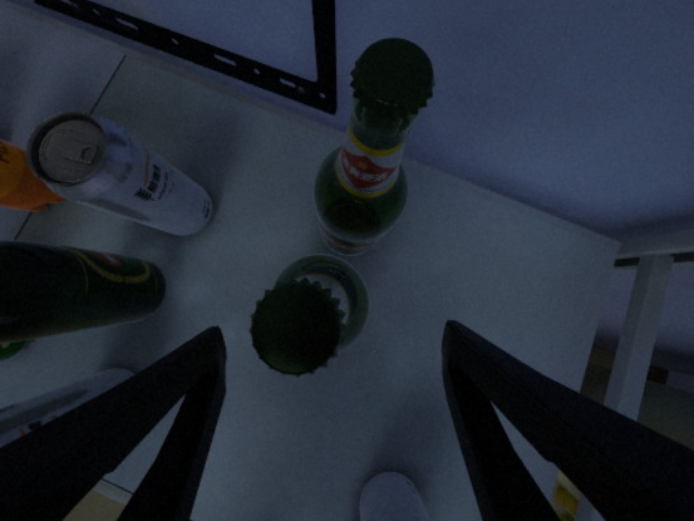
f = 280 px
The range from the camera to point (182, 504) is 2.8 in.
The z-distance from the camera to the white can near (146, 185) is 8.7 in.
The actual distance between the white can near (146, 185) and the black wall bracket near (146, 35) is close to 12.5 in.
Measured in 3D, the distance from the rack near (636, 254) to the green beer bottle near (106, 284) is 22.5 in.
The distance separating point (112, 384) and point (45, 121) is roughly 9.7 in.
